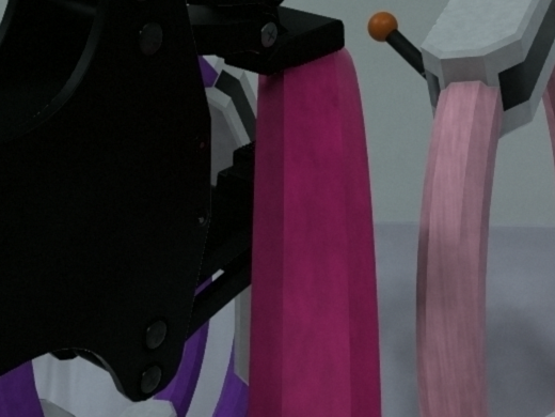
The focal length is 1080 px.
The estimated depth of the light pink ring at (485, 103) from the camera is 40.2 cm.
The spot at pixel (208, 217) appears at a camera distance of 21.6 cm.
Of the spot at pixel (498, 122) and the spot at pixel (347, 206), the more distant from the viewpoint is the spot at pixel (498, 122).
The image puts the spot at pixel (49, 217) at a depth of 18.0 cm.
